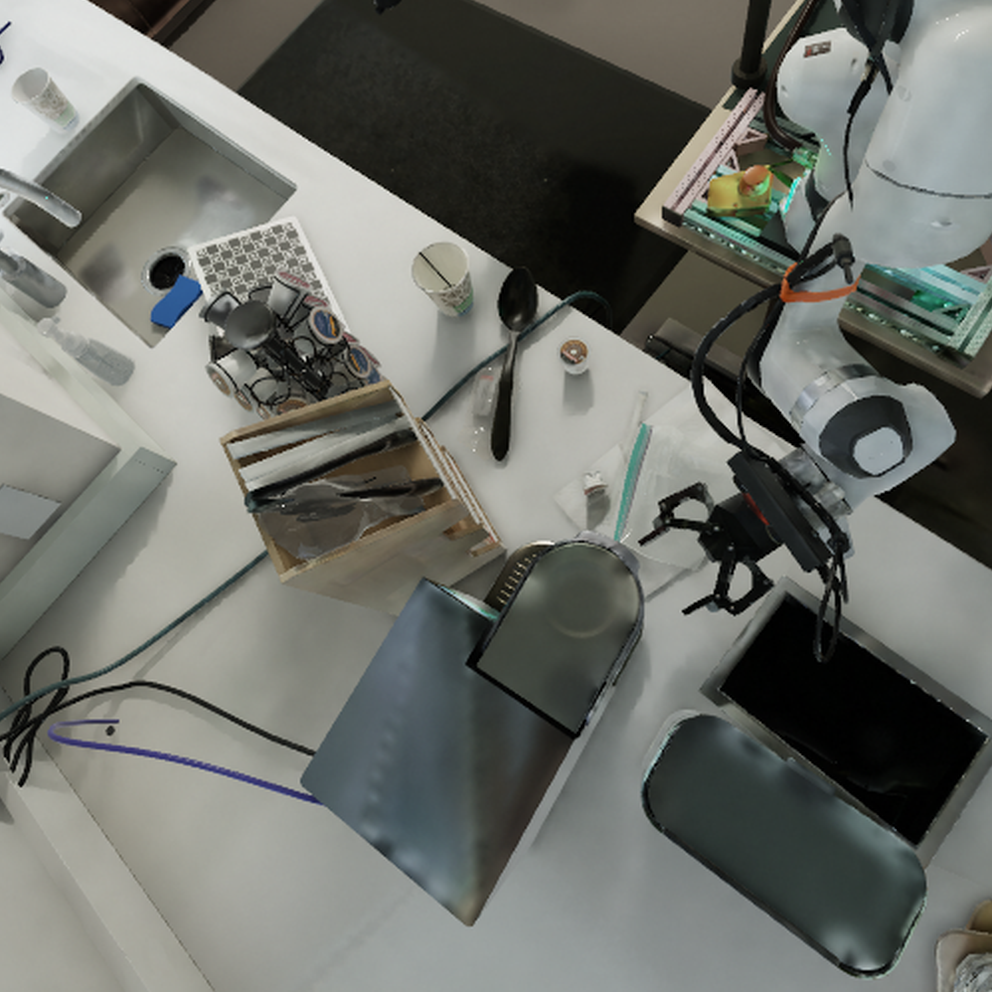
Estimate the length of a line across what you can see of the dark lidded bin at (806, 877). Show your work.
Real span: about 12.8 cm
Edges: (742, 894), (826, 783)
Span in pixels = sqrt((826 - 742)^2 + (894 - 783)^2) = 139 px
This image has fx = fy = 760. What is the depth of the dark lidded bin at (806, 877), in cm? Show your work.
Distance = focal length * real span / span in pixels = 760 * 12.8 / 139 = 70.0 cm
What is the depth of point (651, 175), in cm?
222.0
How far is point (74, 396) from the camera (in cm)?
123.7
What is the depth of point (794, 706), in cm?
110.6
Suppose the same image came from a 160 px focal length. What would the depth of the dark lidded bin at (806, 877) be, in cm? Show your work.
Distance = focal length * real span / span in pixels = 160 * 12.8 / 139 = 14.7 cm
